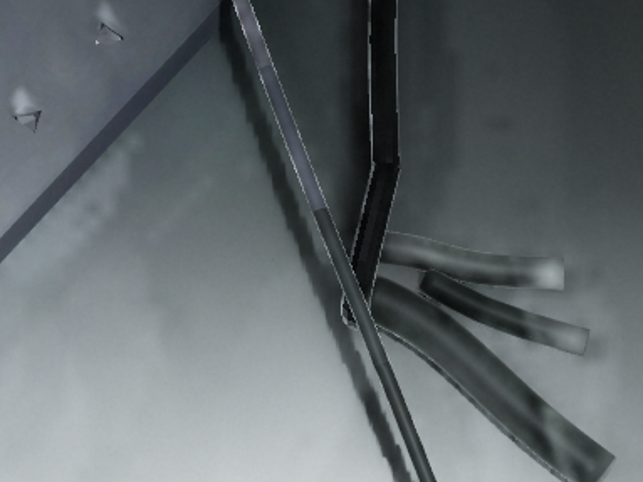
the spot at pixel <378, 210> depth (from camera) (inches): 30
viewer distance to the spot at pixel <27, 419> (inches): 31
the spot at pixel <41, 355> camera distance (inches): 31
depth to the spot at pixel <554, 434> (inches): 30
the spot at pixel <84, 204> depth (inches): 31
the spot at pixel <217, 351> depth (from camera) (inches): 31
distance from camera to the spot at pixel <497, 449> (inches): 30
